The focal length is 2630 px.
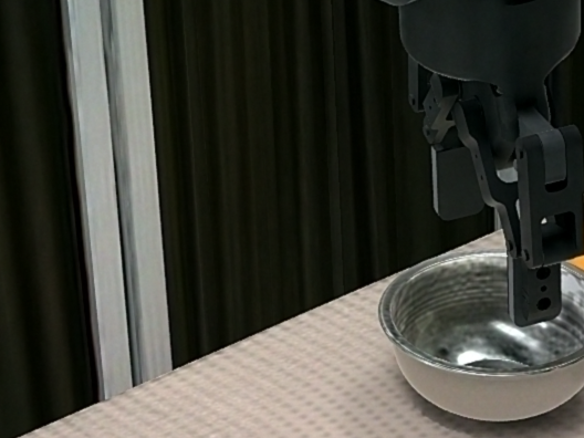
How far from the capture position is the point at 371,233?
82.60 inches

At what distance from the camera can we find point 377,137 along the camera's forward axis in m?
2.078

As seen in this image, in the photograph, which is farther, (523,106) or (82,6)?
(82,6)

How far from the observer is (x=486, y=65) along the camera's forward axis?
106.2cm

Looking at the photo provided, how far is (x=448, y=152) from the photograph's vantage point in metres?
1.174

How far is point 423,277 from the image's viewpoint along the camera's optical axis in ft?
5.066

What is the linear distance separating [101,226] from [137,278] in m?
0.056

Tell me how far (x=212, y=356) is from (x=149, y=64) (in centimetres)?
23.8

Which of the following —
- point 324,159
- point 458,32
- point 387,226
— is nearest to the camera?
point 458,32

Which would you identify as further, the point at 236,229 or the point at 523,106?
the point at 236,229

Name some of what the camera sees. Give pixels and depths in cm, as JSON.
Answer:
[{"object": "small steel bowl", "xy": [539, 368], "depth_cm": 144.9}]

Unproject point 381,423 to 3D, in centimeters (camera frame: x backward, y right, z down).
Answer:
(-150.9, 5.1, 11.7)

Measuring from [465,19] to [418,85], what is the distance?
12.3 cm

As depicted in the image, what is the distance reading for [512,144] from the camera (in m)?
1.081

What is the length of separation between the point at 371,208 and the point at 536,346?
546 millimetres

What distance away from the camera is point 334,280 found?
2058mm

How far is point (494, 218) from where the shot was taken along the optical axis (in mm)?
2343

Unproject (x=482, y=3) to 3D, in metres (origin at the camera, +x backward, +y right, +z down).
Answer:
(-1.046, 0.076, -0.085)
